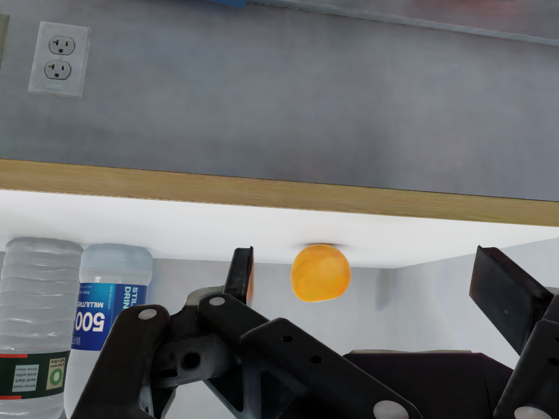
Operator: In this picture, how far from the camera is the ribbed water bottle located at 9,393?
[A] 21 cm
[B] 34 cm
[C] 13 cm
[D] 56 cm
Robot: B
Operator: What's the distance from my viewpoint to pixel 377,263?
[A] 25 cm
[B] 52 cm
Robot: B
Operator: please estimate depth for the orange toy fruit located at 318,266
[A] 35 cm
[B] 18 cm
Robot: A
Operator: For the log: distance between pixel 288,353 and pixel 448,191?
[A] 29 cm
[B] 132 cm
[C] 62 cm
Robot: C
